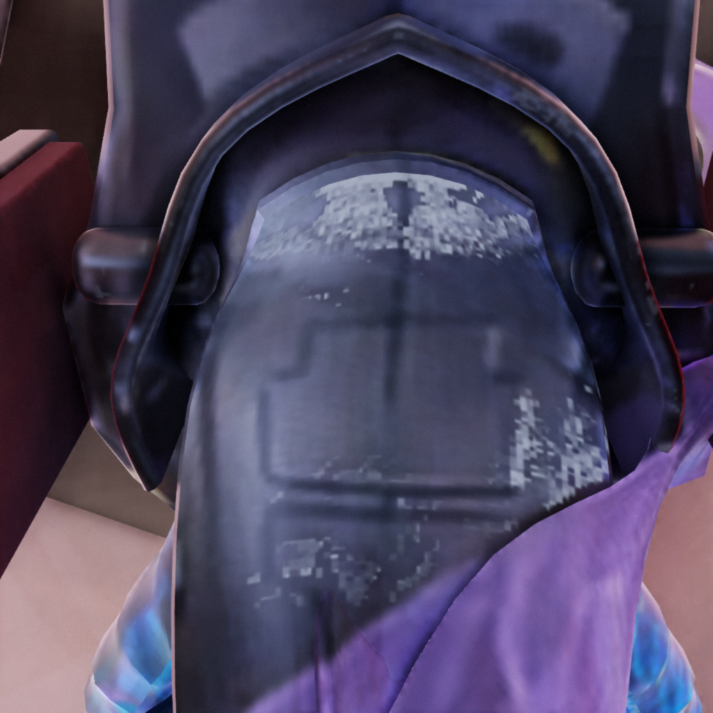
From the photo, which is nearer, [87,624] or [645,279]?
[645,279]

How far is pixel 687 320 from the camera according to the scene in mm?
62

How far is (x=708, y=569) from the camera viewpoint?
0.14m

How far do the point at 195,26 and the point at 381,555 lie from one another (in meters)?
0.04

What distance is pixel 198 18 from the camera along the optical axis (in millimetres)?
51

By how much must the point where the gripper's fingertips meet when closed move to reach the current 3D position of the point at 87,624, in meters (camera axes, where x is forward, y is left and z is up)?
(0.130, 0.078, -0.084)

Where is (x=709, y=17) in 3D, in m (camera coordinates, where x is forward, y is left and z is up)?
(0.152, -0.072, 0.069)

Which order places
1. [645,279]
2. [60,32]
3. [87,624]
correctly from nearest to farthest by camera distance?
1. [645,279]
2. [60,32]
3. [87,624]

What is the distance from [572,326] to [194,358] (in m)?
0.03

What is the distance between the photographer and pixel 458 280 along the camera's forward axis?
5.4 cm

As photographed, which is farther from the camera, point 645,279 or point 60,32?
point 60,32

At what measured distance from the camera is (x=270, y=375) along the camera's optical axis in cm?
5.4

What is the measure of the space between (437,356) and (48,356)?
0.03 m

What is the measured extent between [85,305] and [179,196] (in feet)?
0.06

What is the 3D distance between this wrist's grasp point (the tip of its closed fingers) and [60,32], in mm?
122

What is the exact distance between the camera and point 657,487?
0.174 ft

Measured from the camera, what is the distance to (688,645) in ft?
0.43

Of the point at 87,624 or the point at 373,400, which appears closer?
the point at 373,400

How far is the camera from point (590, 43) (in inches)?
2.01

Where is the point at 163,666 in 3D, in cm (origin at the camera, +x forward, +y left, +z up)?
(6.4, 1.7, -2.7)

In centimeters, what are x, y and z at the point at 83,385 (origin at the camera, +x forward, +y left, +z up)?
(6.9, 2.5, -0.3)

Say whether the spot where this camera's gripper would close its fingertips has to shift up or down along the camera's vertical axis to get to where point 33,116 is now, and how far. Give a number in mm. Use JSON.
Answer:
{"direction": "up", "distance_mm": 44}

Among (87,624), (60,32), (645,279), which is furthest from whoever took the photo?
(87,624)

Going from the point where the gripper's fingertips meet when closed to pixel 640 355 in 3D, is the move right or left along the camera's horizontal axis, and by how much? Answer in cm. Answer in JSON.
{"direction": "right", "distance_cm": 1.9}

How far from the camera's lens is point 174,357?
65 millimetres

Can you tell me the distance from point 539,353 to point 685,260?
0.01 m

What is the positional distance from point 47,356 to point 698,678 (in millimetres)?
120
